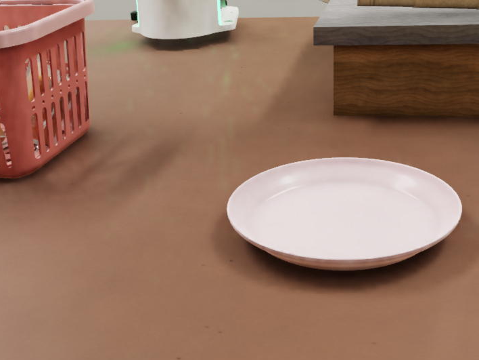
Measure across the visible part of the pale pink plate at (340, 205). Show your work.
Physical span ~ 18.9 cm
Edges: (227, 213), (461, 213)
Span in pixels = 461 - 227 = 234 px
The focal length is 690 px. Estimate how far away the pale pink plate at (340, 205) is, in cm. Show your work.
Depth = focal length * physical span / span in pixels = 690 * 18.9 / 234 = 55.7 cm
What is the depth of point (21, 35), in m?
0.640
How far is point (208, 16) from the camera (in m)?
1.158
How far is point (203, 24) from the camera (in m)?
1.157
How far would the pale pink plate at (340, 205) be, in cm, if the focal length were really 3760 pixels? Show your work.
Depth = focal length * physical span / span in pixels = 3760 * 18.9 / 234 = 303.7 cm
